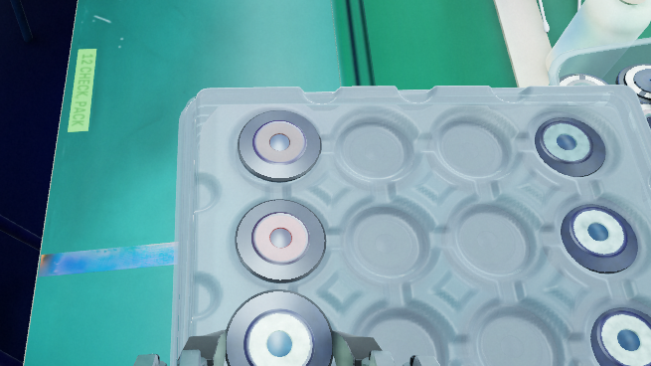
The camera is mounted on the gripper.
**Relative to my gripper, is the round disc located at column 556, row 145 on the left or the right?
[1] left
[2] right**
[2]

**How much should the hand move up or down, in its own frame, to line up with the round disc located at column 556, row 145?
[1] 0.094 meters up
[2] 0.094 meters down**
[1]

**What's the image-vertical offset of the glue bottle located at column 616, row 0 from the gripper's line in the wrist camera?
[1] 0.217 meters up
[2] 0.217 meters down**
[1]

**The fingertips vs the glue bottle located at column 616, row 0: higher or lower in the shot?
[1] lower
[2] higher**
[1]

